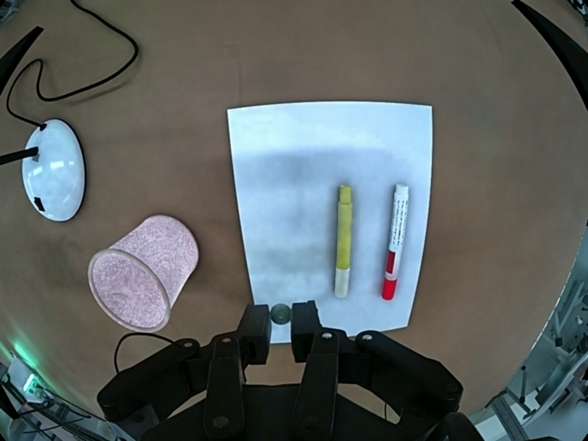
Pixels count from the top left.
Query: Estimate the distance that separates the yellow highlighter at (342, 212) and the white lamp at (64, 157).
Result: Around 32.9 cm.
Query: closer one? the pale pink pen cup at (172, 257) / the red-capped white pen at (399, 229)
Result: That would be the pale pink pen cup.
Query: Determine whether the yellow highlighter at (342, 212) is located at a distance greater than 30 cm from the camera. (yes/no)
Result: no
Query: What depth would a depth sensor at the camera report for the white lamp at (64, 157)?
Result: Close to 19.9 cm.
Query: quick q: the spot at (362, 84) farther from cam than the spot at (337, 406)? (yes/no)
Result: yes
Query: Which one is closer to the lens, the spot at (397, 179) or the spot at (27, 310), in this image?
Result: The spot at (397, 179).
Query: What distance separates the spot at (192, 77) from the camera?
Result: I'd say 20.7 cm.
